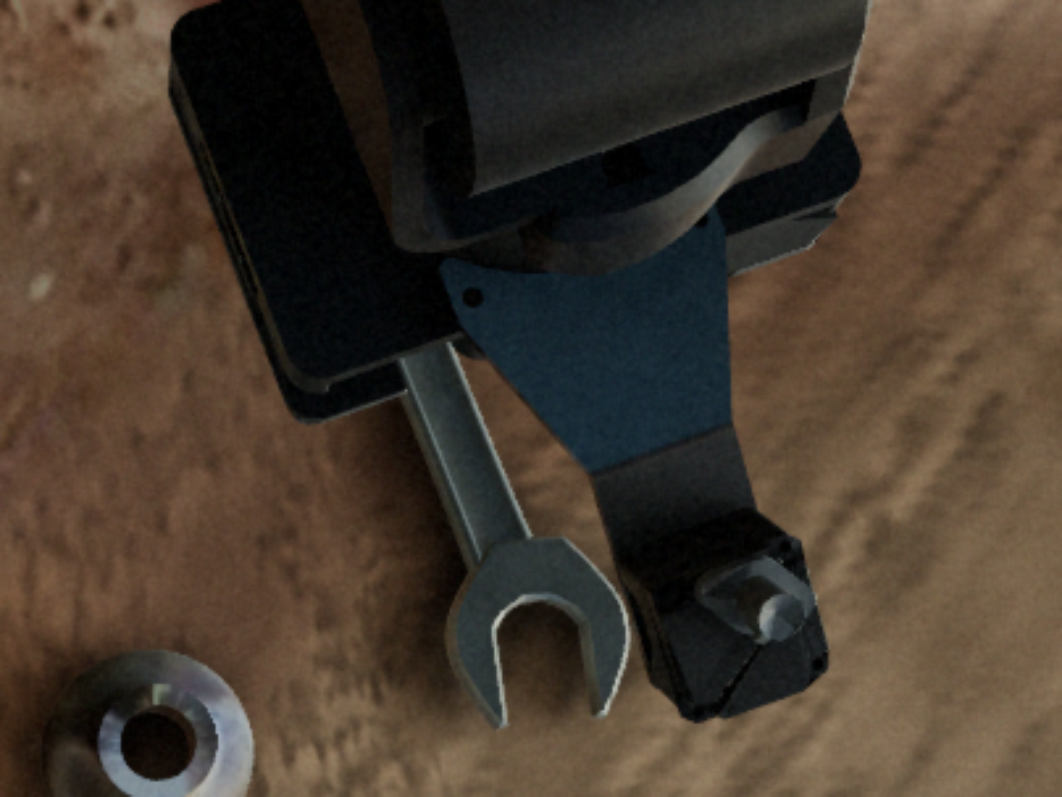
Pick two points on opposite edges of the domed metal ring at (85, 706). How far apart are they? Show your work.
Actual size ≈ 4.2 cm
Opposite edges: (39, 754), (252, 754)
Size in pixels = 252 - 39 = 213 px
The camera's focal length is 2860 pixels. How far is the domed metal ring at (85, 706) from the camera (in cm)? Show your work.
Distance from the camera = focal length × actual size / size in pixels = 2860 × 4.2 / 213 = 56.4 cm
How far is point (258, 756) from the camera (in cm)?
59.1
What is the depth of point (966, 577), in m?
0.649
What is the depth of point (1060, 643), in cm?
65.2
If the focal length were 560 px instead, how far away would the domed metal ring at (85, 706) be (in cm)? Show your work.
Distance from the camera = focal length × actual size / size in pixels = 560 × 4.2 / 213 = 11.0 cm
